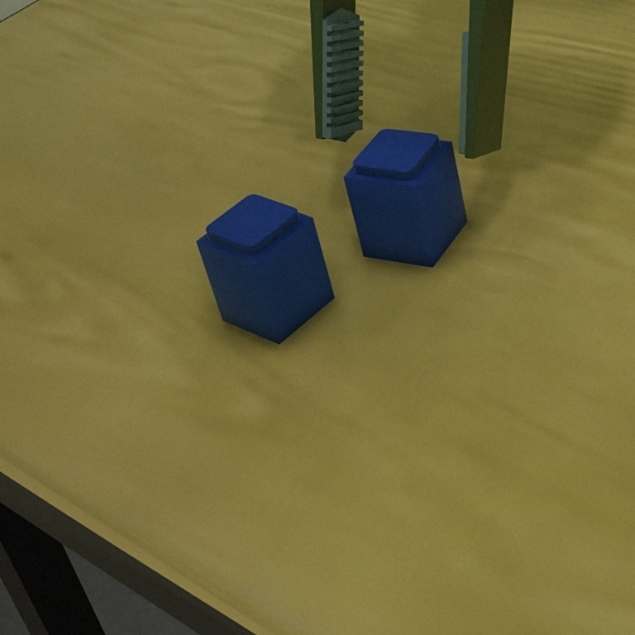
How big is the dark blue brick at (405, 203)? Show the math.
Physical span ≈ 5.5 cm
Edge pixels: (391, 129), (418, 265)
Apparent span = √((418 - 391)² + (265 - 129)²) = 139 px
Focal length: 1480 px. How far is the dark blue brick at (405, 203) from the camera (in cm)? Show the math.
Depth = focal length × physical span / apparent span = 1480 × 5.5 / 139 = 58.6 cm
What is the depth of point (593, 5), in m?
0.729
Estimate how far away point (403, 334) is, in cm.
55.0
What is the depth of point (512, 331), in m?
0.540
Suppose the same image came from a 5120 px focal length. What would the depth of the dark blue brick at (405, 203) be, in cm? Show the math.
Depth = focal length × physical span / apparent span = 5120 × 5.5 / 139 = 202.6 cm
